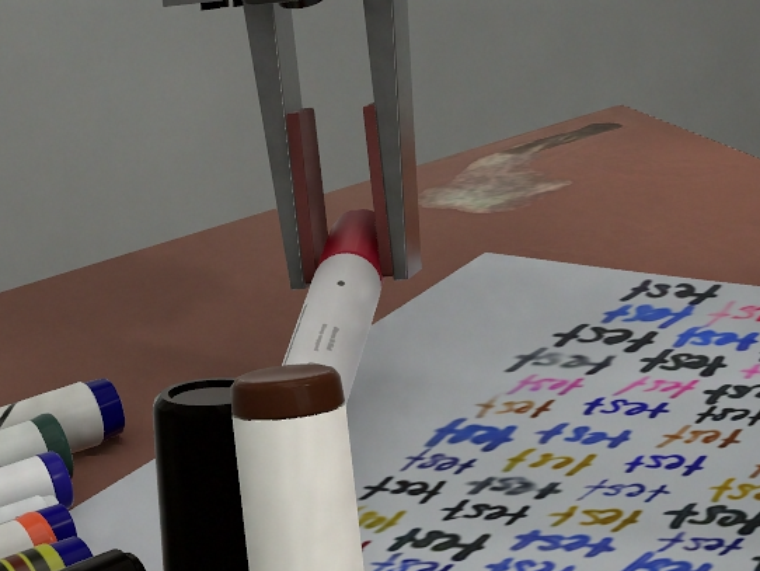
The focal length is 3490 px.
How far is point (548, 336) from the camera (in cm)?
89.2
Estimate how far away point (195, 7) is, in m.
1.486
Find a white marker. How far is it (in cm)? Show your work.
Pixel: (309, 418)
Edges: (241, 494), (354, 482)
Span in the image = √((354 − 241)² + (494 − 482)²) = 114 px
Actual span ≈ 1.5 cm
Distance = focal length × actual span ÷ span in the image = 3490 × 1.5 ÷ 114 = 45.9 cm
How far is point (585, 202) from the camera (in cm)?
99.1
